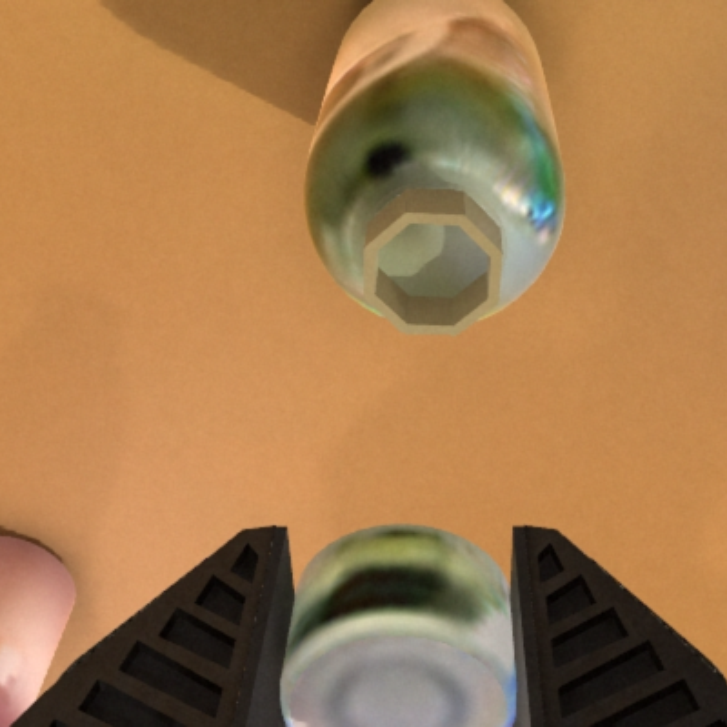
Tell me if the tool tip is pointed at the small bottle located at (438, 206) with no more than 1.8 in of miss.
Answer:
Yes.
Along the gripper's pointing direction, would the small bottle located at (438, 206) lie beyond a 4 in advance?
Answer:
No.
